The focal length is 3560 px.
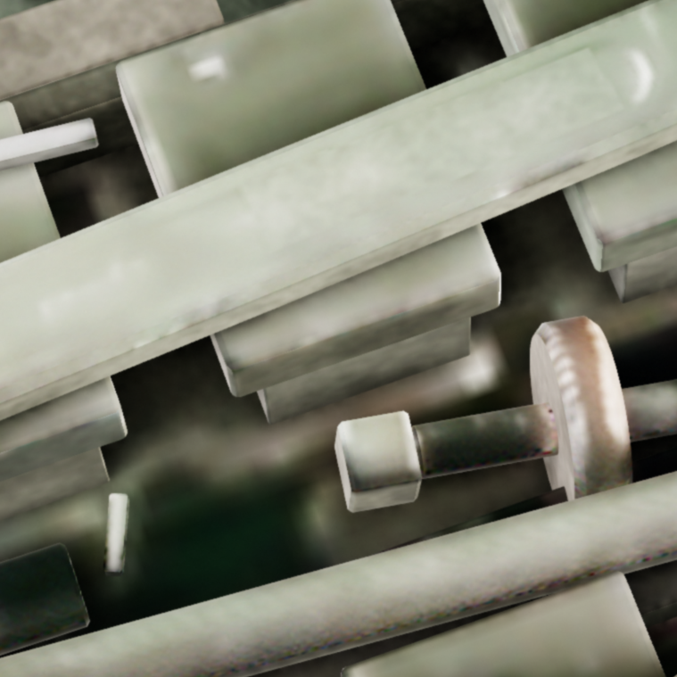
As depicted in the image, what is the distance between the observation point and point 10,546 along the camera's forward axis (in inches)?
22.79

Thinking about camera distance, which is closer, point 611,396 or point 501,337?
point 611,396

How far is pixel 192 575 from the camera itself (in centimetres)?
57.6

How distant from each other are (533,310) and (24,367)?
9.3cm

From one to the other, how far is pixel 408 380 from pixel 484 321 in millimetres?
16

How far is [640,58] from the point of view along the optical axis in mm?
559

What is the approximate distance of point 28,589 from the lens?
1.828ft

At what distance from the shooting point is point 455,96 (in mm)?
558

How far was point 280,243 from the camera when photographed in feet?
1.80

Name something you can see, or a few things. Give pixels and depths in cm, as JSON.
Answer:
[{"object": "metal bolt", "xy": [560, 431], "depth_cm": 55.7}, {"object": "thin white bar", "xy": [2, 157], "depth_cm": 56.3}, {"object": "long ring spanner", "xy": [270, 623], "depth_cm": 53.7}, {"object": "small white bar", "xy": [120, 503], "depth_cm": 57.7}]

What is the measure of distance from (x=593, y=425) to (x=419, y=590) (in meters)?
0.04

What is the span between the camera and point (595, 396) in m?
0.55

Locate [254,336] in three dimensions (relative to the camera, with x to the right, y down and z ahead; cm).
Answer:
(-1.3, 0.0, 55.6)

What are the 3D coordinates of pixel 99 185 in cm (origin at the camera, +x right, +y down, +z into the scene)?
(-4.0, -2.6, 60.0)

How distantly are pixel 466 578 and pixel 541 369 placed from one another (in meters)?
0.04

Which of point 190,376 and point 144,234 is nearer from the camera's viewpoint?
point 144,234

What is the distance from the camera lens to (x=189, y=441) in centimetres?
58.4
